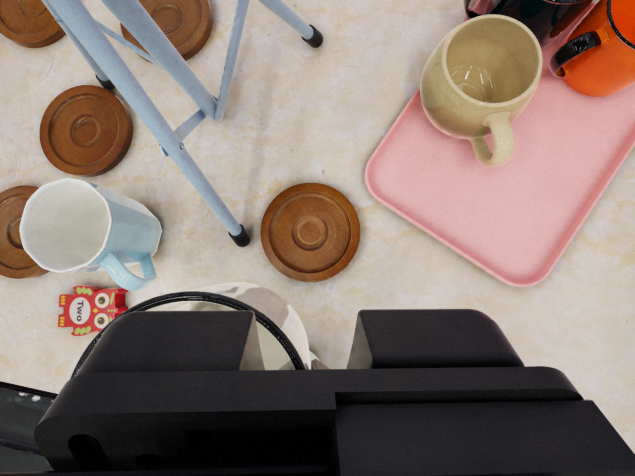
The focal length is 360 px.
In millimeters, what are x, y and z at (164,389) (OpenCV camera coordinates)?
(-16, 16, 38)

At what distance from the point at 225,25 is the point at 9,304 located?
0.424m

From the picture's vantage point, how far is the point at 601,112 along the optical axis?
0.389m

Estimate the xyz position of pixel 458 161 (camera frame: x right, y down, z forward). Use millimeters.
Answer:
(156, -85, 396)

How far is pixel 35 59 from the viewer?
45.1 cm

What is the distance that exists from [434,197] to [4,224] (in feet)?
1.654

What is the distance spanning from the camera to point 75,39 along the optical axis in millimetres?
317

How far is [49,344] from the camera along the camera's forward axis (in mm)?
419

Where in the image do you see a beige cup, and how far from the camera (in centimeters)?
(457, 99), 31.7 centimeters

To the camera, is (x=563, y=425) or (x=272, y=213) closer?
(x=563, y=425)

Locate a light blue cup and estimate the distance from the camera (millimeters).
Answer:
(109, 230), 307 millimeters

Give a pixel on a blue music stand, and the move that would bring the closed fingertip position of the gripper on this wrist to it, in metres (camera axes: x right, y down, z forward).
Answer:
(123,80), offset (-0.109, -0.151, 0.055)

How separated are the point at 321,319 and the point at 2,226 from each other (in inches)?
15.56

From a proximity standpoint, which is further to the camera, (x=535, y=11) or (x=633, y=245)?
(x=633, y=245)

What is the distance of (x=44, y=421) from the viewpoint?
36 mm

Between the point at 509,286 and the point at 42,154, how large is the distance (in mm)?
569

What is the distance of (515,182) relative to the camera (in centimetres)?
39.0

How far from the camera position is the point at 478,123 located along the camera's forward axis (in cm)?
33.0

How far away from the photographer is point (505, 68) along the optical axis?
371 millimetres

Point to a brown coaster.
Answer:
[310, 213]

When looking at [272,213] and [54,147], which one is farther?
[54,147]
